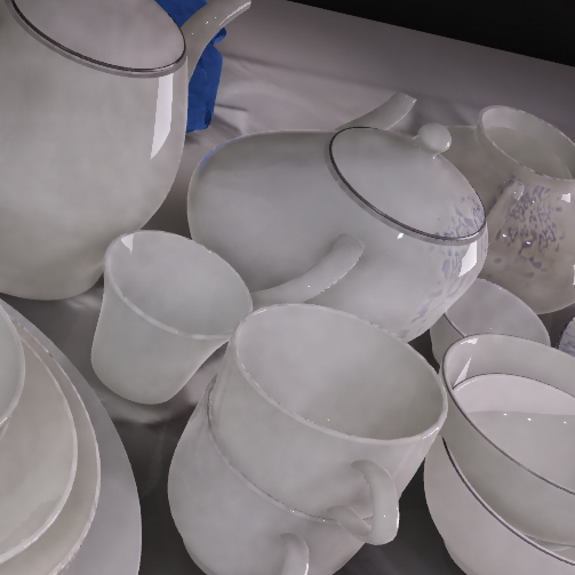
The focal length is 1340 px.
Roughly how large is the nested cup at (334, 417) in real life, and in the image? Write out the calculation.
Physical size ≈ 8.5 cm
Edge pixels: (219, 368), (425, 456)
Size in pixels = √((425 − 219)² + (456 − 368)²) = 224 px
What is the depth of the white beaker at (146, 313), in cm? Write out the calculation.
Physical size ≈ 7.9 cm
Edge pixels: (93, 367), (211, 250)
Size in pixels = √((211 − 93)² + (367 − 250)²) = 166 px
Depth = focal length × physical size ÷ size in pixels = 1340 × 7.9 ÷ 166 = 63.8 cm
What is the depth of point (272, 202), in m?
0.65
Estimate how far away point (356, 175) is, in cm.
63.7
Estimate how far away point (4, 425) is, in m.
0.47
